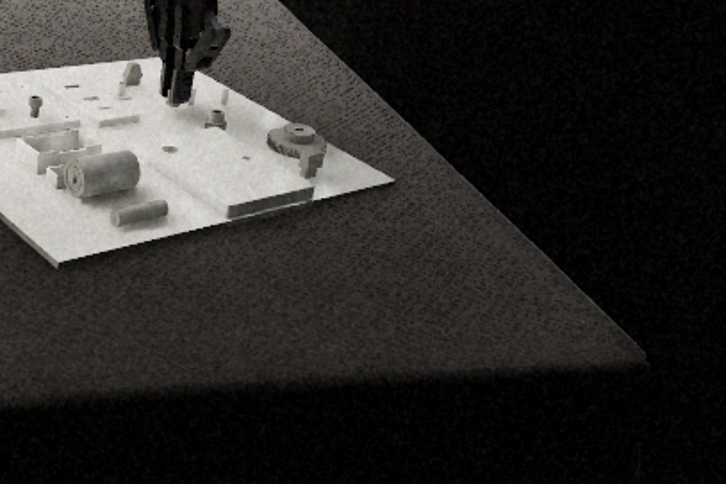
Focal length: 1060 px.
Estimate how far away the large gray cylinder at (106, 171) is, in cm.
90.7
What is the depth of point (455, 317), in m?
0.83
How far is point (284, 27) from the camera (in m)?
1.53
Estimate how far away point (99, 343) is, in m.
0.72
